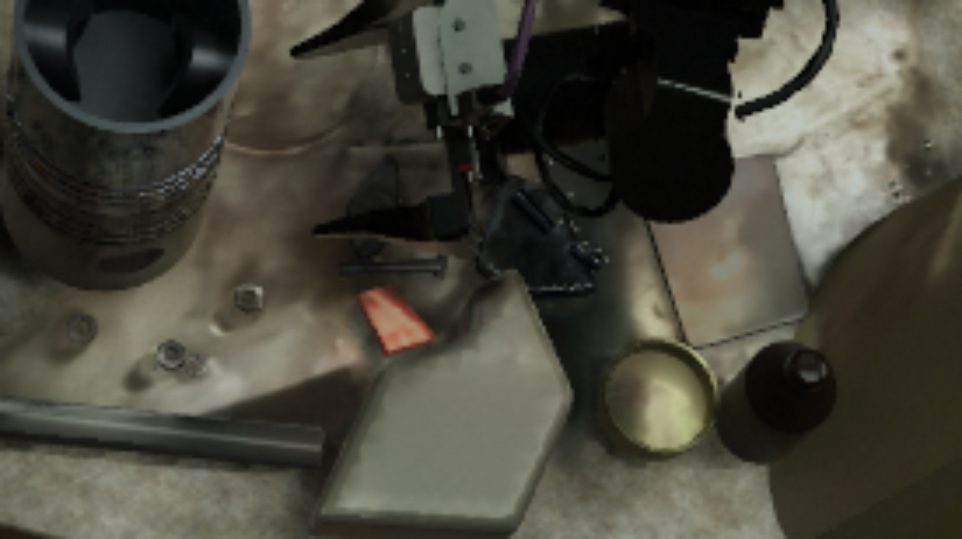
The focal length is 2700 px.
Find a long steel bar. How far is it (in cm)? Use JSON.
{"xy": [243, 435], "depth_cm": 135.8}
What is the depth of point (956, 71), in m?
1.529
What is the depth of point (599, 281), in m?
1.445
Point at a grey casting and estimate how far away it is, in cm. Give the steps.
Location: (421, 453)
Edge pixels: (374, 385), (545, 463)
Span in the image = √((545 − 374)² + (463 − 385)²) = 188 px
True span ≈ 9.4 cm
Depth = focal length × true span ÷ span in the image = 2700 × 9.4 ÷ 188 = 135.0 cm
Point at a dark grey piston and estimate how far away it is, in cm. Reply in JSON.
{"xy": [148, 257], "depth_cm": 137.5}
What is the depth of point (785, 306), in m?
1.447
